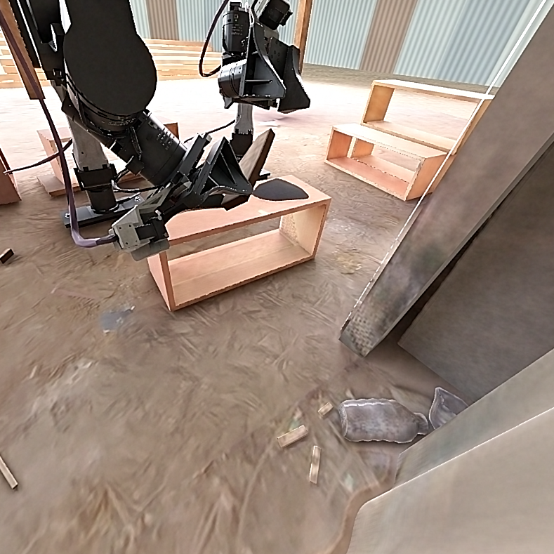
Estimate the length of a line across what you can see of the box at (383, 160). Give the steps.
Real span: about 19.6 cm
Endpoints: (375, 187), (391, 135)
Apparent span = sqrt((391 - 375)^2 + (187 - 135)^2) = 54 px
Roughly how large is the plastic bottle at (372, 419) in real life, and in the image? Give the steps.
Real span: about 10.7 cm
Endpoints: (341, 419), (427, 421)
Apparent span = sqrt((427 - 341)^2 + (421 - 419)^2) = 86 px
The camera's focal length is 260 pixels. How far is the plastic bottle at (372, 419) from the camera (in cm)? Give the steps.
Distance = focal length * real span / apparent span = 260 * 10.7 / 86 = 32.3 cm
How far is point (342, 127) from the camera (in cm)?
103.4
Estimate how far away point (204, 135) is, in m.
0.298
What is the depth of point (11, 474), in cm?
29.5
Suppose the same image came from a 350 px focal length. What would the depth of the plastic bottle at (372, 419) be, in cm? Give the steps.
Distance = focal length * real span / apparent span = 350 * 10.7 / 86 = 43.5 cm
